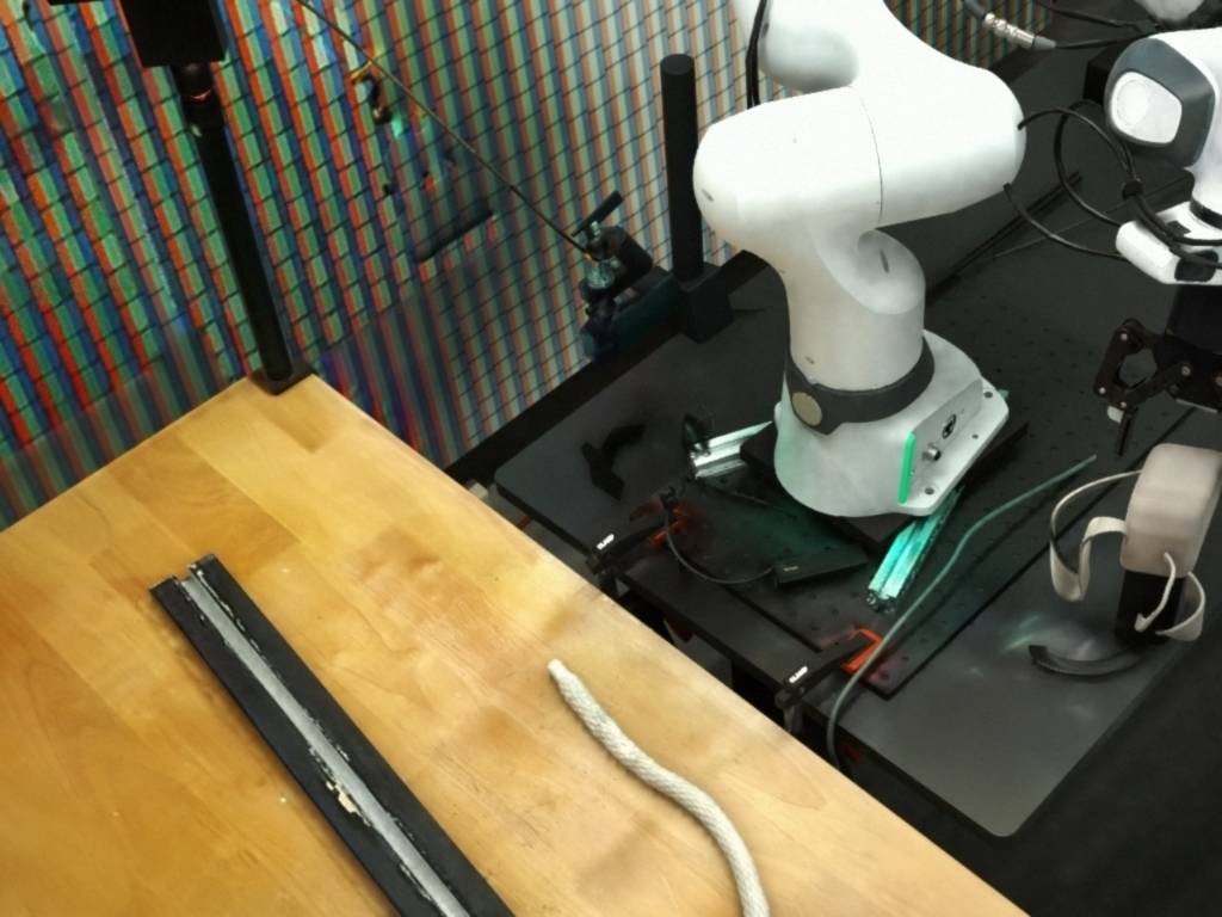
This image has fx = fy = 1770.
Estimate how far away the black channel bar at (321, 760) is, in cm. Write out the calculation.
Actual span ~ 7.0 cm
Edge pixels: (294, 783), (359, 729)
Span in pixels = sqrt((359 - 294)**2 + (783 - 729)**2) = 85 px
Depth = focal length * actual span / span in pixels = 1770 * 7.0 / 85 = 145.8 cm
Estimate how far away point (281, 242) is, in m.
2.113
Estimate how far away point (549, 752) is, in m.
1.463
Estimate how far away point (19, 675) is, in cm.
156.2
